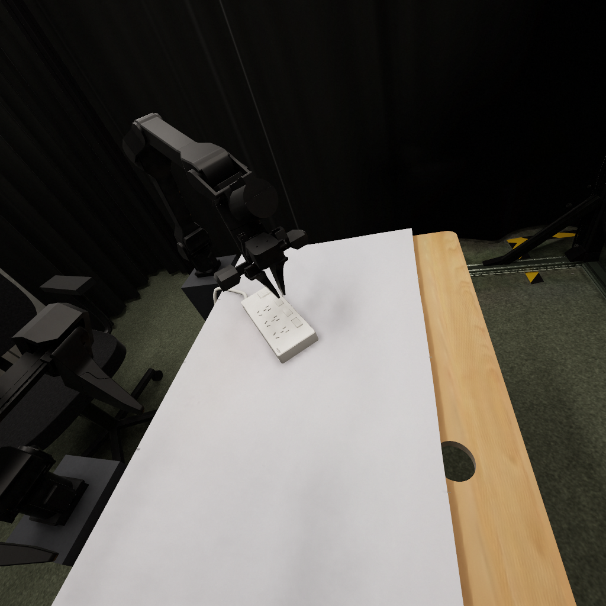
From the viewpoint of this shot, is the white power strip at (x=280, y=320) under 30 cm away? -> no
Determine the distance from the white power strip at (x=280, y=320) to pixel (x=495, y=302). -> approx. 115 cm
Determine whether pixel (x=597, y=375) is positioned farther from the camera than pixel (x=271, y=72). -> no
